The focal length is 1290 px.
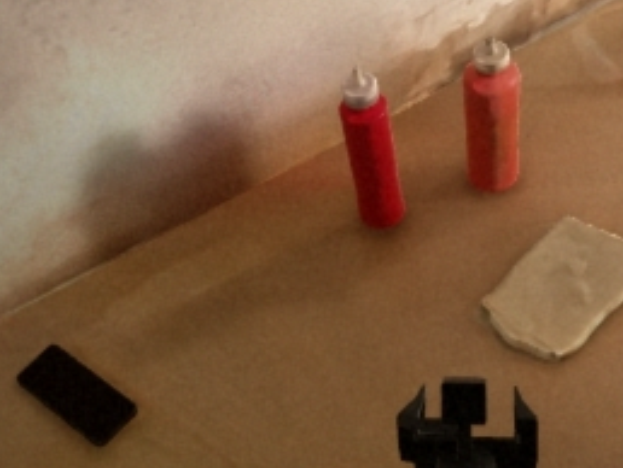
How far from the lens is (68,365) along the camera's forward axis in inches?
64.00

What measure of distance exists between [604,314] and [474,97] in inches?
12.05

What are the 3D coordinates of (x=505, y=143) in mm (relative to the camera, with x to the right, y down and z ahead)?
(244, -113, 1651)

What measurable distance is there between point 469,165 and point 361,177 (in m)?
0.17

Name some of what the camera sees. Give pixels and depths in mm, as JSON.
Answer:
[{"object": "small dough slab", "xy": [573, 283], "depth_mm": 1600}, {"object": "red squeeze bottle", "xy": [380, 155], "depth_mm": 1595}, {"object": "orange-red squeeze bottle", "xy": [493, 126], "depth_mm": 1620}, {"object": "black phone", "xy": [80, 408], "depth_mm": 1581}]

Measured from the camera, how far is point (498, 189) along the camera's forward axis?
1715mm

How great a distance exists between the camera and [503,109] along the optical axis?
1599mm

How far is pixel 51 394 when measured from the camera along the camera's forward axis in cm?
160.1

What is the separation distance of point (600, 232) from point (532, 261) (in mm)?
94

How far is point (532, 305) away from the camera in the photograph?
1.59 m

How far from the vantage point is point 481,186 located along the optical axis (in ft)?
5.63

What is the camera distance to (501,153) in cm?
166.1

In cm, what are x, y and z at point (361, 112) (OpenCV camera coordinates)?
(5.8, -14.3, 154.6)

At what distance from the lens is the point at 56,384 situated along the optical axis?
1609 millimetres
